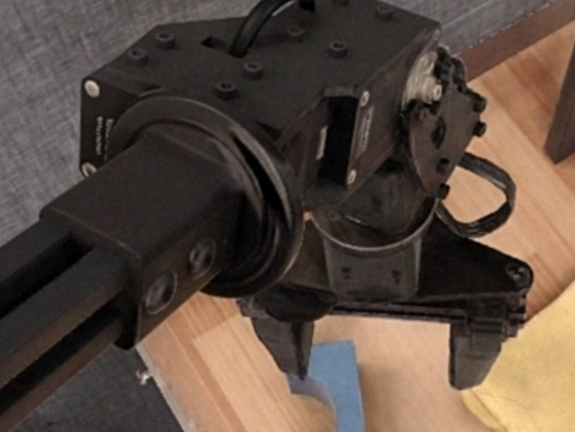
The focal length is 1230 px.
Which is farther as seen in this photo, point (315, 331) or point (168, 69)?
point (315, 331)

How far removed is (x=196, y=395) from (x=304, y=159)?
28.1 cm

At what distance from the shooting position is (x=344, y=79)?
27.5 centimetres

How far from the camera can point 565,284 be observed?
550 mm

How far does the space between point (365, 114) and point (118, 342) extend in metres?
0.08

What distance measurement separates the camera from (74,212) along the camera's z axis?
9.10 inches

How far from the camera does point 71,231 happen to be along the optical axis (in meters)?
0.23

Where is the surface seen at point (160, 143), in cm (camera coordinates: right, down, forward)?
(-2.6, -1.5, 25.4)

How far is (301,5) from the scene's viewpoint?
0.31 m

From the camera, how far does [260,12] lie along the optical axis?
0.28 m

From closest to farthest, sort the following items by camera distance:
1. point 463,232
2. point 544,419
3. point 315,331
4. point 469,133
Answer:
1. point 469,133
2. point 463,232
3. point 544,419
4. point 315,331

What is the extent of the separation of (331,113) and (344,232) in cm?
8.5

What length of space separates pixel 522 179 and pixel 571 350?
0.289 ft

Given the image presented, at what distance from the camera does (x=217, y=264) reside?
10.08 inches

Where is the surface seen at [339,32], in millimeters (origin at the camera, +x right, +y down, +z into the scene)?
(13, -44, 293)

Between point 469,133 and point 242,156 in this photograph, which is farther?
point 469,133

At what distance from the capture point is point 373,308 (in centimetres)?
42.1

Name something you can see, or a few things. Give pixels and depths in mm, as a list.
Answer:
- blue arch block [329,370]: 509 mm
